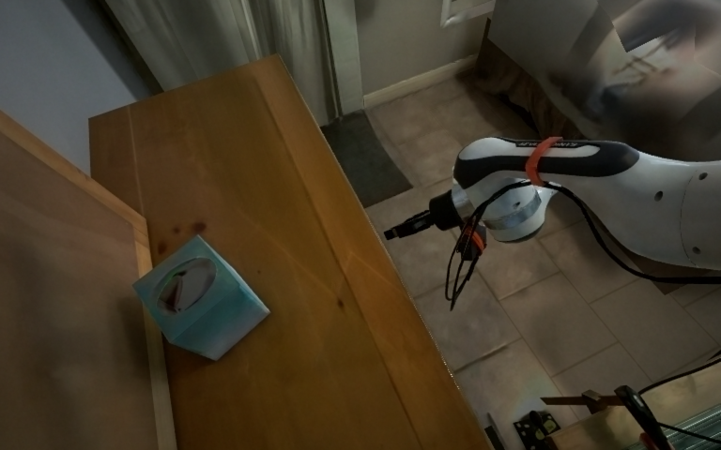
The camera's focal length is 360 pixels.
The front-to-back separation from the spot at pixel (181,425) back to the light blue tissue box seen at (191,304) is nine centimetres.
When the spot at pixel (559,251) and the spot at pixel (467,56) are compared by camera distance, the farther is the spot at pixel (467,56).
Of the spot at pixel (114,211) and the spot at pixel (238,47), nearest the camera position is the spot at pixel (114,211).
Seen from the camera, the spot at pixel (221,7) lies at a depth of one hundred thirty-seven centimetres.
